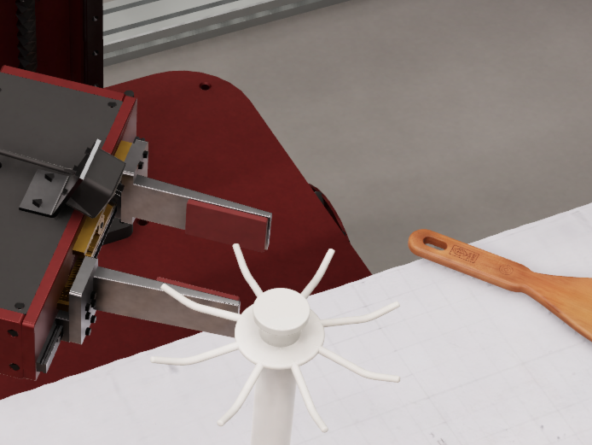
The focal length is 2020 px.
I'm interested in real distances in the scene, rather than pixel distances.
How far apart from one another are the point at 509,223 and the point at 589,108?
25.3cm

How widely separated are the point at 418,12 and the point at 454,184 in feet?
1.111

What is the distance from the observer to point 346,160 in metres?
2.537

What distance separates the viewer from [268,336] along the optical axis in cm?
88.2

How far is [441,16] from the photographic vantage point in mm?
2752

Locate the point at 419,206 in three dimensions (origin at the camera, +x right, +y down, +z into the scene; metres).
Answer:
(0.152, -0.020, 2.486)

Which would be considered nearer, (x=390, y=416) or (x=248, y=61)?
(x=390, y=416)

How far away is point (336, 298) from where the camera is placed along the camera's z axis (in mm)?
1475

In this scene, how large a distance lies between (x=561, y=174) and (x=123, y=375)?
123.1 centimetres

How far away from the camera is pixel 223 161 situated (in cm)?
201.5

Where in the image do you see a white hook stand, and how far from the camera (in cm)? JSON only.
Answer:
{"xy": [281, 314], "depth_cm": 87.8}

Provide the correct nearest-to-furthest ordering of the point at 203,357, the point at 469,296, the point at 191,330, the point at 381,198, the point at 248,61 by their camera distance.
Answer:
the point at 203,357 → the point at 469,296 → the point at 191,330 → the point at 381,198 → the point at 248,61

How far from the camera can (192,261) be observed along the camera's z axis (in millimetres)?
1916

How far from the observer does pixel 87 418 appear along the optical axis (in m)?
1.382

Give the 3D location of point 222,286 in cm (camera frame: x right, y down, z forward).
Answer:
(-6.9, 6.0, 189.6)

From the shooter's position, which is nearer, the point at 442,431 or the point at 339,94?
the point at 442,431

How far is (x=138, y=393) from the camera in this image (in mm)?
1401

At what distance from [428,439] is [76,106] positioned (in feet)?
1.511
